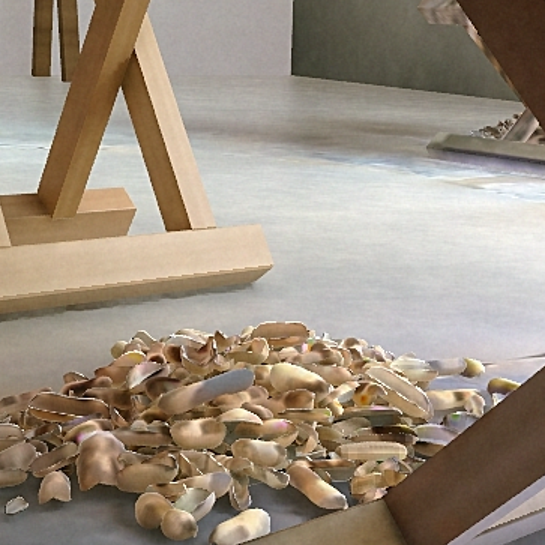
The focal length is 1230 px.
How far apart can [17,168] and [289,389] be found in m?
1.071

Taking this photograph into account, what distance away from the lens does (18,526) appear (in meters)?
0.509

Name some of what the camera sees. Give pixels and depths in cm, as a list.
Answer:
- loose peanut shell (219, 385): 58.7 cm

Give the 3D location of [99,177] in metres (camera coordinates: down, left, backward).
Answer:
(-0.118, 0.216, -1.540)

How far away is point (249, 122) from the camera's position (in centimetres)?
235.9

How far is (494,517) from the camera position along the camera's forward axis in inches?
16.10

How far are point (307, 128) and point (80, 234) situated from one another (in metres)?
1.212

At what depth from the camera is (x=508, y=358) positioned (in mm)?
783

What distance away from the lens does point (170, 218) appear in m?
0.951

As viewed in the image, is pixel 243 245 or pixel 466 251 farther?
pixel 466 251

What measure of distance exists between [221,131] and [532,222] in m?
0.961

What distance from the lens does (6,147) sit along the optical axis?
1.826 meters

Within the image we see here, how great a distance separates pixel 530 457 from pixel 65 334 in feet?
1.569

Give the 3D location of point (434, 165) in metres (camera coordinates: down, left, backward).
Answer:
(-0.154, -0.234, -1.769)

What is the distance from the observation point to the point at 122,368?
0.636 meters

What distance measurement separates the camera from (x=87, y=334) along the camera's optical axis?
81.0 centimetres
